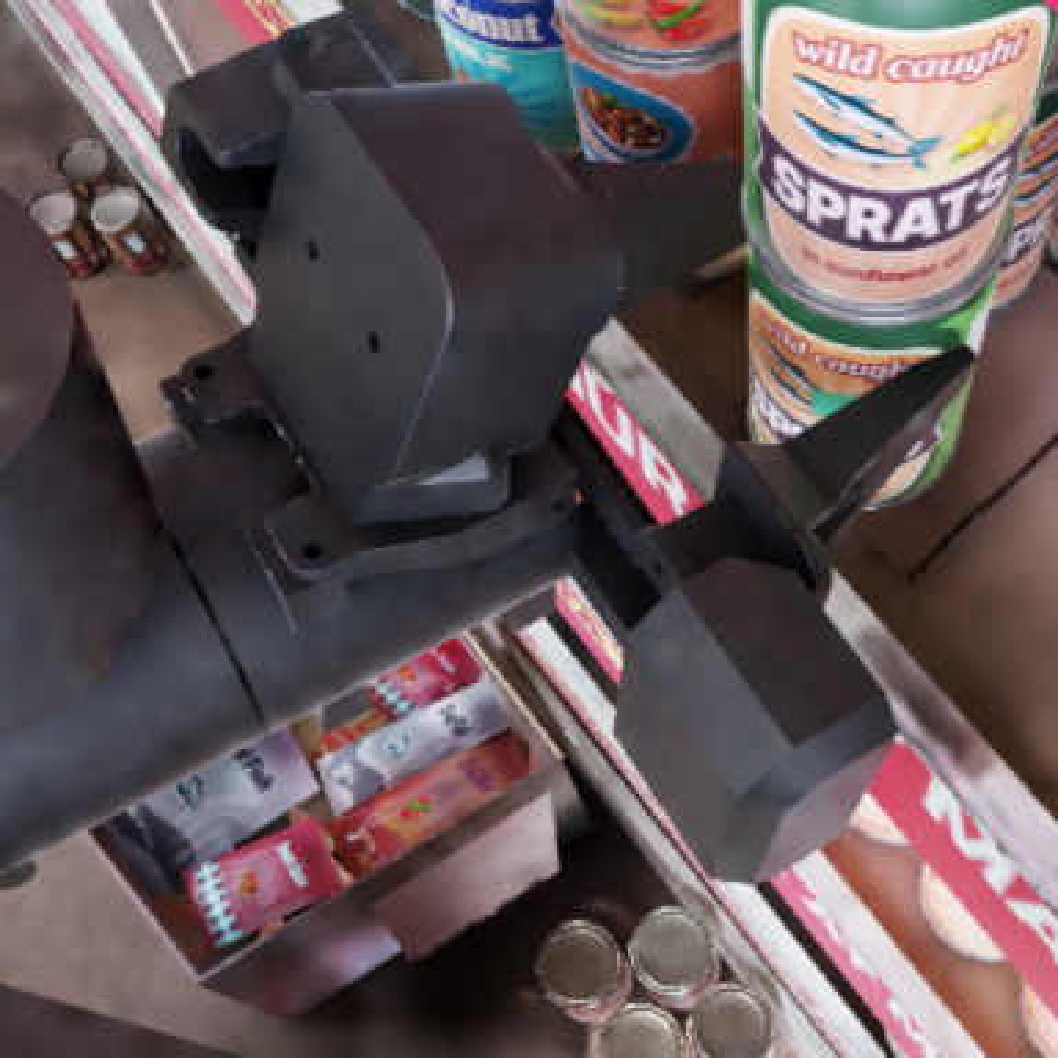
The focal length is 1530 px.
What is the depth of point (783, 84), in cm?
24.4
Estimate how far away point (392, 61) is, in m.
0.299
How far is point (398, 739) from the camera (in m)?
1.116
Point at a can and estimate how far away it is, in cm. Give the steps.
Location: (585, 965)
Edge pixels: (555, 1002), (616, 941)
Apparent size = √((616 − 555)² + (1002 − 941)²) = 86 px
Actual size ≈ 6.3 cm
Depth = focal length × actual size / apparent size = 1530 × 6.3 / 86 = 112.1 cm
